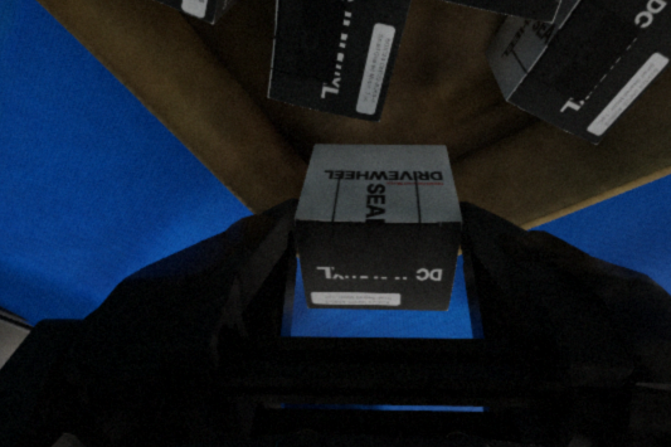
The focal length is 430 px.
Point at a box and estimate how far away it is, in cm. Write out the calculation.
Position in the image: (400, 244)
Opposite edges: (294, 226), (461, 228)
Span in pixels = sqrt((461 - 294)^2 + (228 - 226)^2) = 167 px
Real span: about 5.8 cm
Depth = focal length * real span / span in pixels = 430 * 5.8 / 167 = 14.9 cm
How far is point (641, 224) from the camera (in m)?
0.286
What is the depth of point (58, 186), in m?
0.283
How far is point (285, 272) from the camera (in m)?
0.138
